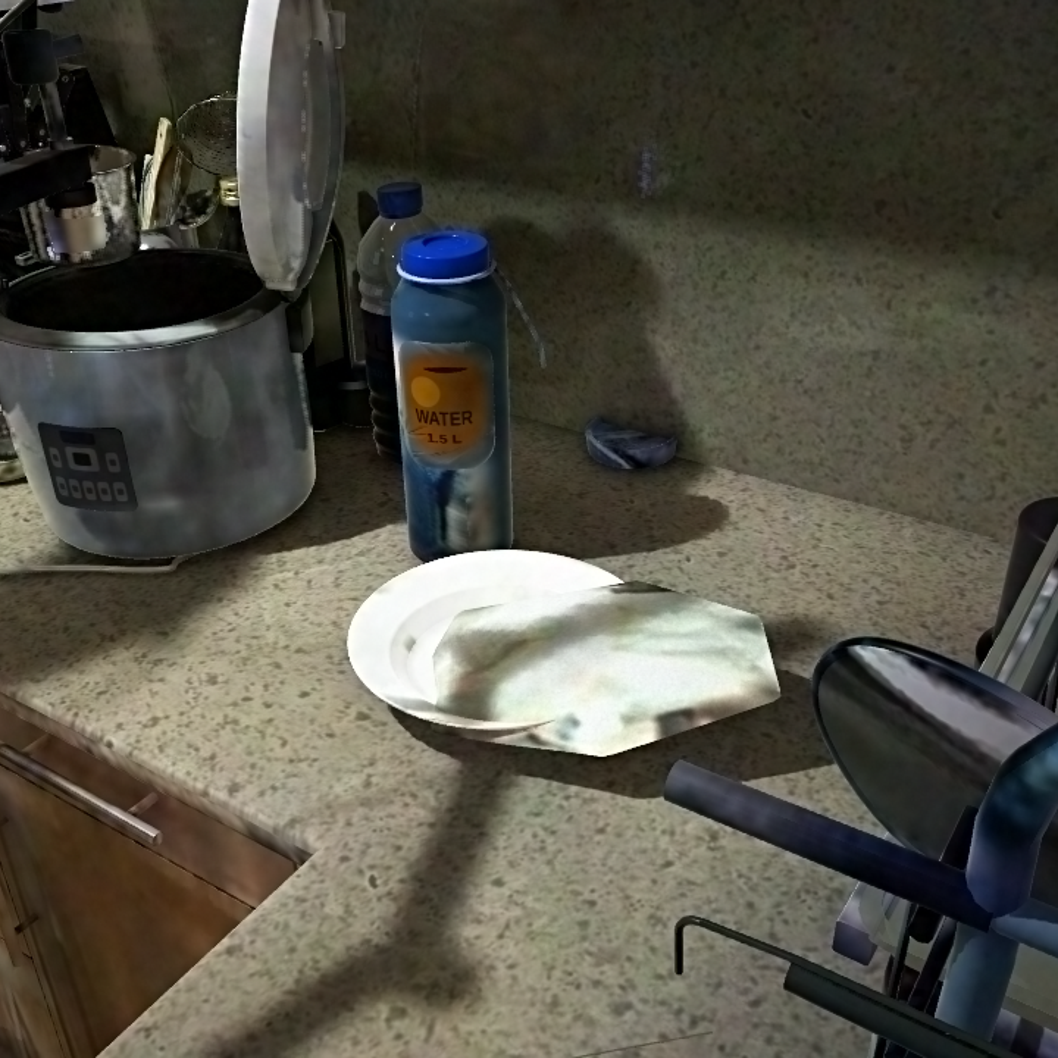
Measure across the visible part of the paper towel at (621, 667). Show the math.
Physical size ≈ 23.4 cm
Edge pixels: (436, 700), (766, 642)
Size in the image = √((766 − 436)² + (700 − 642)²) = 335 px
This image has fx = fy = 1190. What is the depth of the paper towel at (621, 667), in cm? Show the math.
Depth = focal length × physical size / size in the image = 1190 × 23.4 / 335 = 83.1 cm
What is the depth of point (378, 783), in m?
0.806
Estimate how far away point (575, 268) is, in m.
1.189
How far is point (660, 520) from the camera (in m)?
1.106
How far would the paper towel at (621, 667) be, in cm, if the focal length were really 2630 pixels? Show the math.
Depth = focal length × physical size / size in the image = 2630 × 23.4 / 335 = 183.7 cm
